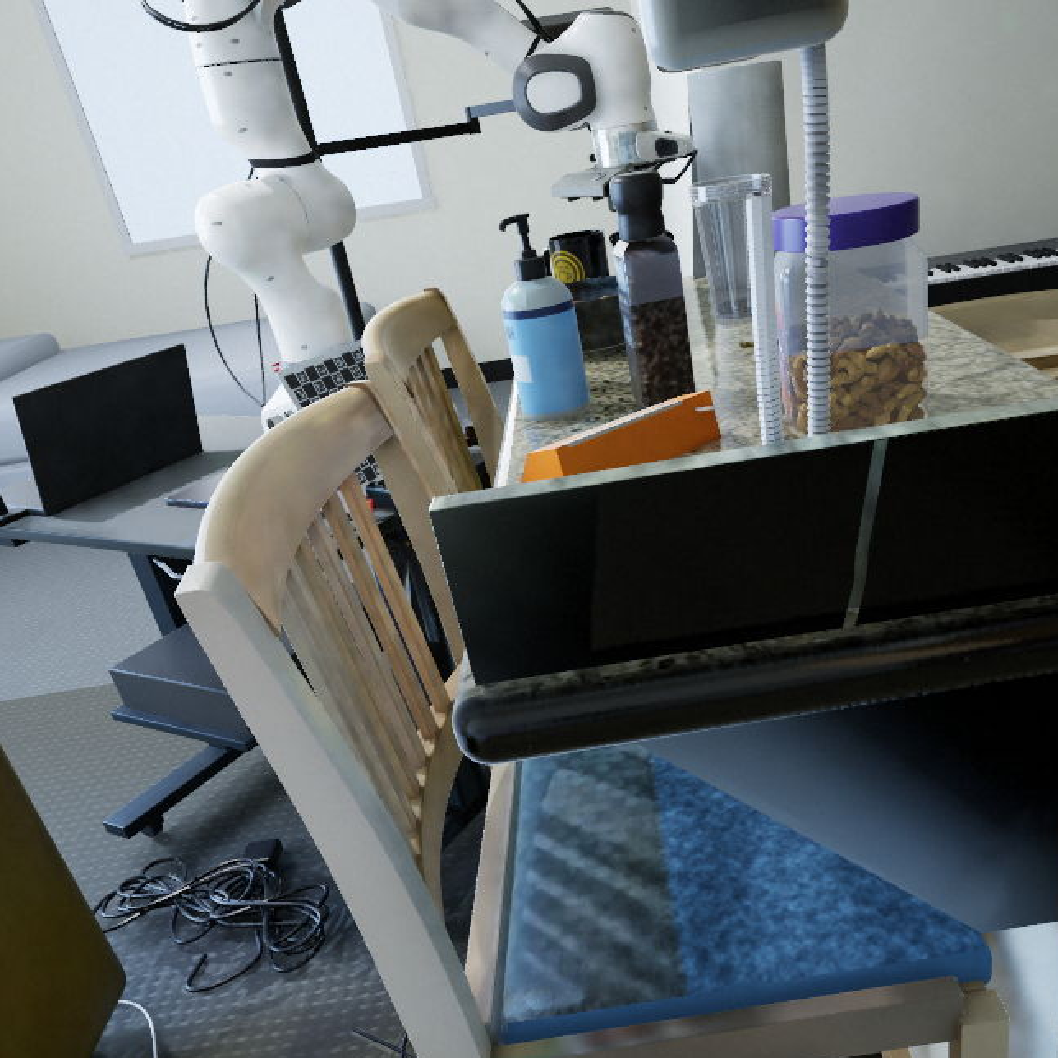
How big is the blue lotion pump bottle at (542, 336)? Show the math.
Real span ≈ 12.5 cm
Opposite edges: (533, 280), (557, 418)
Span in the image = √((557 - 533)² + (418 - 280)²) = 140 px
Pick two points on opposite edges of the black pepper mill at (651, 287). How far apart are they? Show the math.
Real span ≈ 6.2 cm
Opposite edges: (618, 292), (683, 284)
Span in the image = √((683 - 618)² + (292 - 284)²) = 65 px
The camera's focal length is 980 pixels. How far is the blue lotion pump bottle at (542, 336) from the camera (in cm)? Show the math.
Distance from the camera = focal length · real span / span in the image = 980 · 12.5 / 140 = 87.5 cm
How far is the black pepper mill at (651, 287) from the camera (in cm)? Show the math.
Distance from the camera = focal length · real span / span in the image = 980 · 6.2 / 65 = 93.5 cm
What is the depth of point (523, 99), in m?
1.262
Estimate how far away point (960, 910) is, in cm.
63.4
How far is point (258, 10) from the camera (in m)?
1.273
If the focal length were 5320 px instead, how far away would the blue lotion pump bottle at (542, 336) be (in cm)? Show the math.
Distance from the camera = focal length · real span / span in the image = 5320 · 12.5 / 140 = 475.0 cm
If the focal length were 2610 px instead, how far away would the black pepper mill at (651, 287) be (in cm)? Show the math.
Distance from the camera = focal length · real span / span in the image = 2610 · 6.2 / 65 = 249.0 cm
